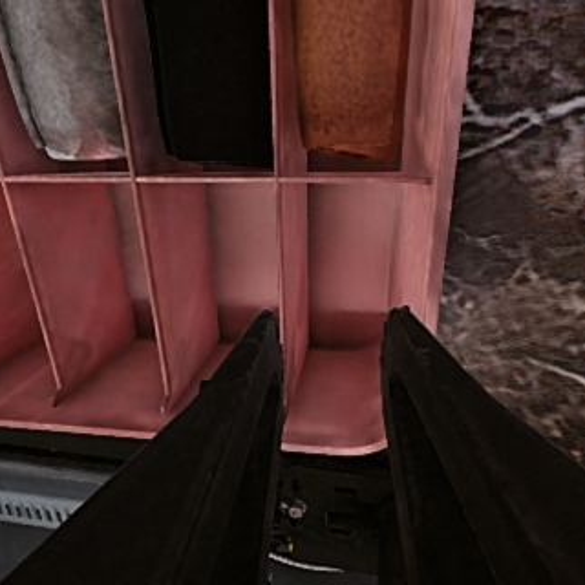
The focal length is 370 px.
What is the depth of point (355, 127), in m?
0.14
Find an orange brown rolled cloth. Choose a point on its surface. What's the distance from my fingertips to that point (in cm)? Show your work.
Where the fingertips would meet: pixel (332, 328), depth ≈ 9.2 cm
Orange brown rolled cloth: pixel (351, 77), depth ≈ 13.4 cm
Ahead = object depth - fingertip depth = 13.4 - 9.2 = 4.2 cm
Right of the fingertips ≈ 0.9 cm
Down from the fingertips ≈ -8.7 cm
Total distance = √(ahead² + right² + down²) = √(4.2² + 0.9² + (-8.7)²) = 9.7 cm
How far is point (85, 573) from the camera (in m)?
0.03
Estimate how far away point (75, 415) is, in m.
0.18
